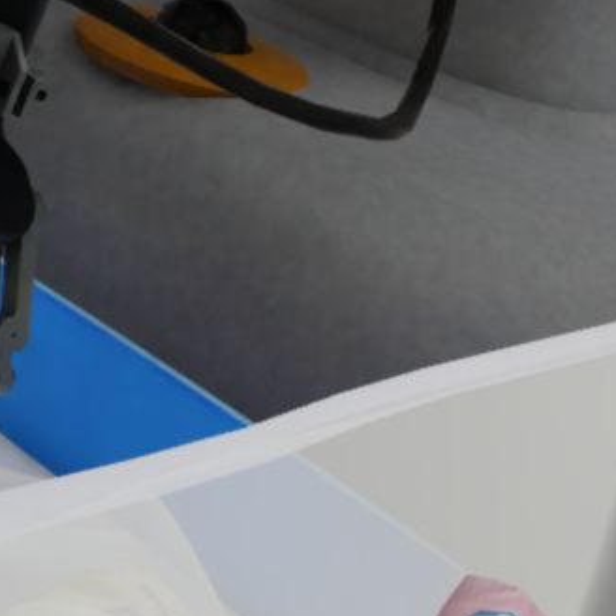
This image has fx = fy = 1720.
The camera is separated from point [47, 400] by 0.587 m.
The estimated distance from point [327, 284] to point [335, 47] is 0.165 m.
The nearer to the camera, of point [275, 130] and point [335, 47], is point [275, 130].
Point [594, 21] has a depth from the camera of 0.711 m.
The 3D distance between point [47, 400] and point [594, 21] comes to 0.283 m.
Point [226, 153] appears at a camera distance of 0.624 m.
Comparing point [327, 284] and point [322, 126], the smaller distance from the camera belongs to point [322, 126].
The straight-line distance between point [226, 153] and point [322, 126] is 0.263 m.
